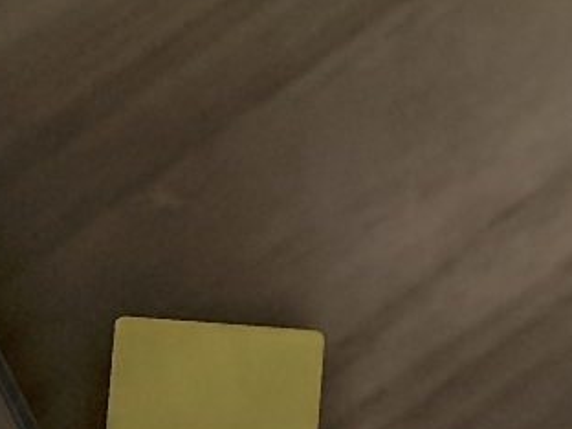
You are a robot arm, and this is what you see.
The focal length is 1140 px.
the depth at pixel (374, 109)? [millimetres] 167 millimetres
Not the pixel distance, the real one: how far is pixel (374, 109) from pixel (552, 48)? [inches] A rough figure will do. 1 inch
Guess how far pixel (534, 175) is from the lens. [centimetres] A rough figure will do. 17 centimetres
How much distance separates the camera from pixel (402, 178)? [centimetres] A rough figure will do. 17 centimetres
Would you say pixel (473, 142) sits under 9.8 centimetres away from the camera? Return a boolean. False
